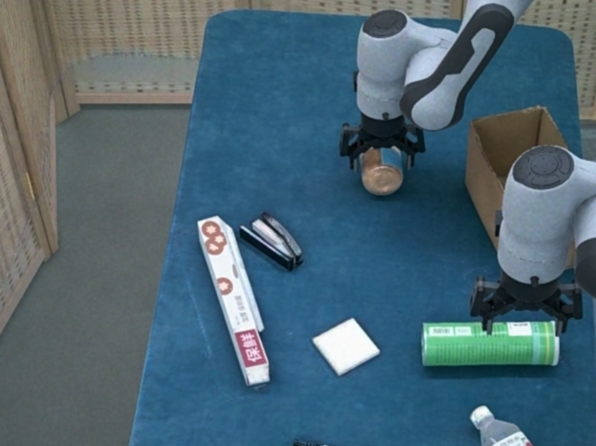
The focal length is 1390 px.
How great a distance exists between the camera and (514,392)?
2182 mm

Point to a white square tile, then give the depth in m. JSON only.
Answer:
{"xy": [345, 350], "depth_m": 2.231}

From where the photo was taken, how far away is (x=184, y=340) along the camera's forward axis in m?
2.26

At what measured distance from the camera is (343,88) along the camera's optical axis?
263.1cm

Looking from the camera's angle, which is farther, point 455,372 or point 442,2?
point 442,2

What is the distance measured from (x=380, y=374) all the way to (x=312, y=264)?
0.25 meters

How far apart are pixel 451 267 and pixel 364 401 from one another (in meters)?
0.31

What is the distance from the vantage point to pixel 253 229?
241.1 cm

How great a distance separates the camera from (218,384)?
2.20 m

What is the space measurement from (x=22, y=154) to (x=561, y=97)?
1.18 m

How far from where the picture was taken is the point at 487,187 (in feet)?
7.63

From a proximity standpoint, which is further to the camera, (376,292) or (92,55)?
(92,55)

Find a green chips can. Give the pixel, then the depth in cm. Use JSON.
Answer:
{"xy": [458, 346], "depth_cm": 216.9}

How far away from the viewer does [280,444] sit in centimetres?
213.0

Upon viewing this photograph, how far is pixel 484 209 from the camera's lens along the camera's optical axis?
7.794 feet

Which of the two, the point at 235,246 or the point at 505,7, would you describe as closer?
the point at 505,7

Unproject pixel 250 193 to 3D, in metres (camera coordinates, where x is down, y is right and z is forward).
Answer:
(-0.052, -0.084, 2.465)

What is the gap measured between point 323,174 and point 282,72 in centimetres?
27.8

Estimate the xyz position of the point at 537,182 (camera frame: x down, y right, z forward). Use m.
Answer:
(-0.048, 0.279, 1.617)
